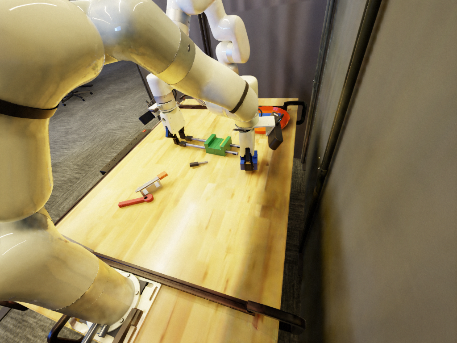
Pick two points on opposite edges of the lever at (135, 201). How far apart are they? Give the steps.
Real size ≈ 12.5 cm
Edges: (118, 206), (153, 197)
Size in the image = sqrt((153 - 118)^2 + (206 - 197)^2) = 36 px
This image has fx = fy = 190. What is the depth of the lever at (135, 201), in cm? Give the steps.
Distance = focal length * real size / size in the image = 190 * 12.5 / 36 = 66.0 cm
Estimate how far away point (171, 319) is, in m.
0.426
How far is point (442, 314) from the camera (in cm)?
16.8
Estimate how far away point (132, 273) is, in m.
0.503
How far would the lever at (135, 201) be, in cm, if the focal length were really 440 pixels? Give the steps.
Distance = focal length * real size / size in the image = 440 * 12.5 / 36 = 152.8 cm
